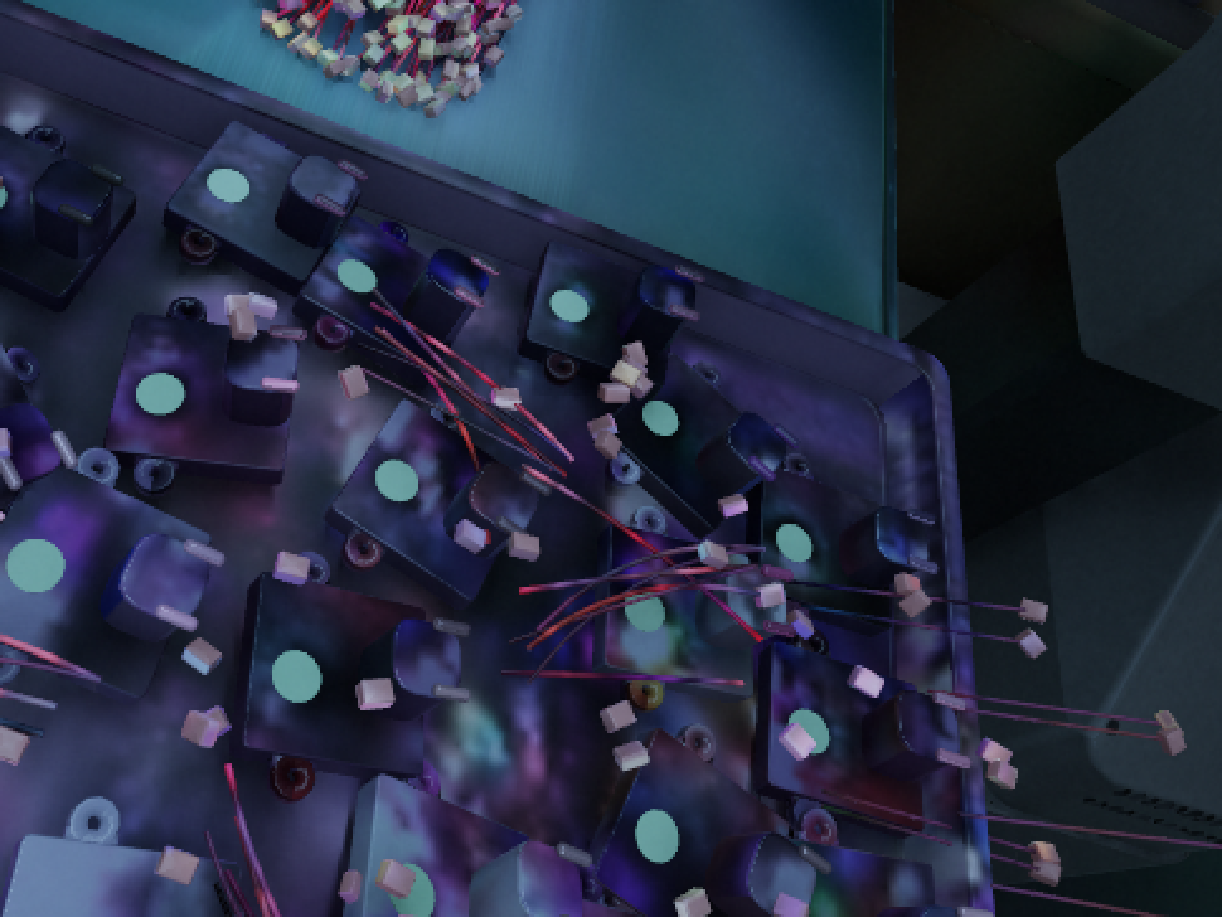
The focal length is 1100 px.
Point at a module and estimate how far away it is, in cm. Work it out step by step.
Pixel: (298, 731)
Edges: (239, 670), (468, 697)
Size in pixels = √((468 - 239)² + (697 - 670)²) = 231 px
True size ≈ 4.3 cm
Distance from the camera = focal length × true size / size in pixels = 1100 × 4.3 / 231 = 20.5 cm
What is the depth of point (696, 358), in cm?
30.0
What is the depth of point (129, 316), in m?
0.252
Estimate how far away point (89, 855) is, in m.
0.179
